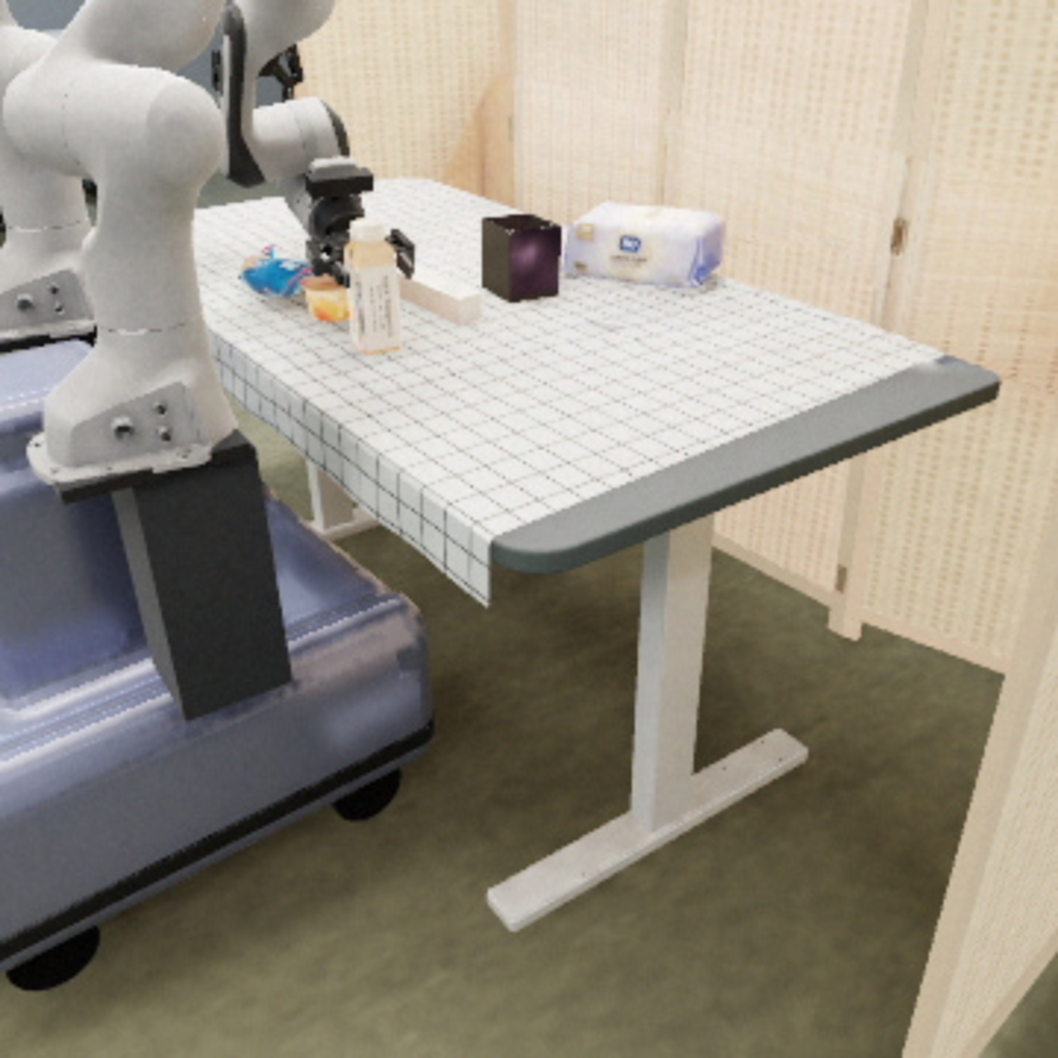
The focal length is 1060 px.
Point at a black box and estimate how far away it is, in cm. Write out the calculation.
Position in the image: (530, 260)
Endpoints: (481, 257), (561, 257)
Size in pixels = 561 − 481 = 80 px
True size ≈ 12.5 cm
Distance = focal length × true size ÷ size in pixels = 1060 × 12.5 ÷ 80 = 165.6 cm
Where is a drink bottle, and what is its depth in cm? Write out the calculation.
Position in the image: (365, 324)
Endpoints: (368, 241), (377, 352)
Size in pixels = √((377 − 368)² + (352 − 241)²) = 111 px
True size ≈ 14.5 cm
Distance = focal length × true size ÷ size in pixels = 1060 × 14.5 ÷ 111 = 138.5 cm
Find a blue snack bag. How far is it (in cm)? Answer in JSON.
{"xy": [268, 283], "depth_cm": 161.4}
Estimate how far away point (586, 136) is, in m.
2.257
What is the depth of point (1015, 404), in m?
1.688
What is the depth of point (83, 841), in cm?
130.8
